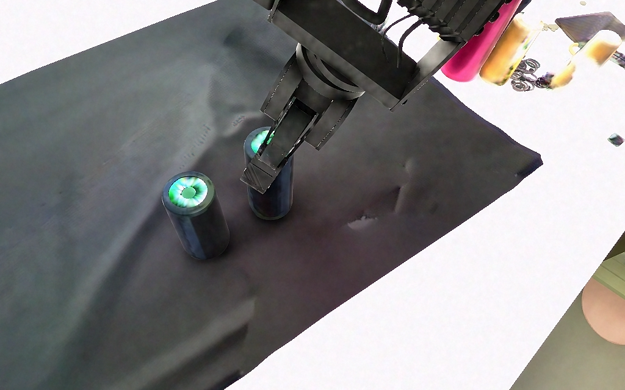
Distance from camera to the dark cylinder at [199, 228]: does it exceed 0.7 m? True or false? False.
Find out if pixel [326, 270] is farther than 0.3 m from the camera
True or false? True.
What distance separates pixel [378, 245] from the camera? 0.468 m.
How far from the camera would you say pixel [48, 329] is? 0.386 m.
